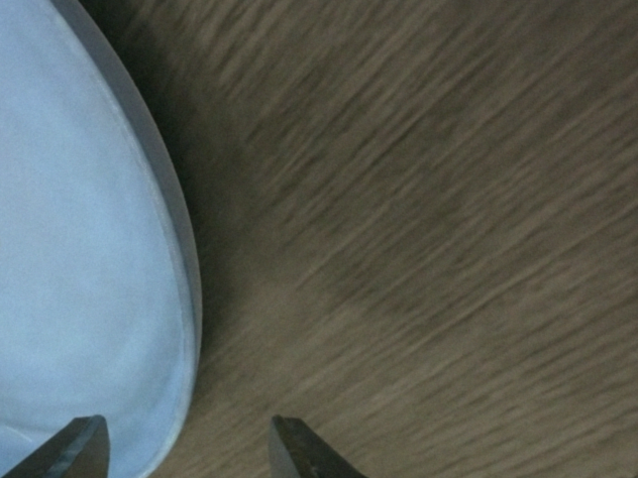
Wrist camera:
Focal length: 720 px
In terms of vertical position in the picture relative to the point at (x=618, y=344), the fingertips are further down.
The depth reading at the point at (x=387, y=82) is 15 cm.
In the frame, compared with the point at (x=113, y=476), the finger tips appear higher.
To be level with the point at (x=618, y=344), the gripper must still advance 1 cm.
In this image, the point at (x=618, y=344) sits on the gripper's right.
